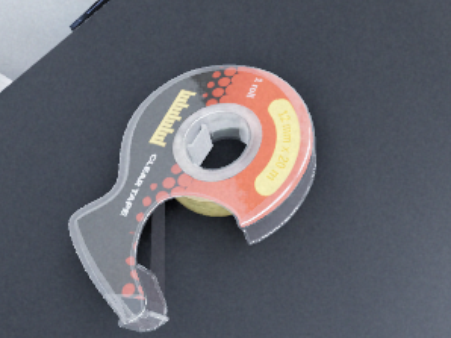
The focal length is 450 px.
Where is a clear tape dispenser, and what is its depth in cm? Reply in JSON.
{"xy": [165, 162], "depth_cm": 14.8}
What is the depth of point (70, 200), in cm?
16.4
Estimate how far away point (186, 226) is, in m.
0.151
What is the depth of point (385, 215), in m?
0.142
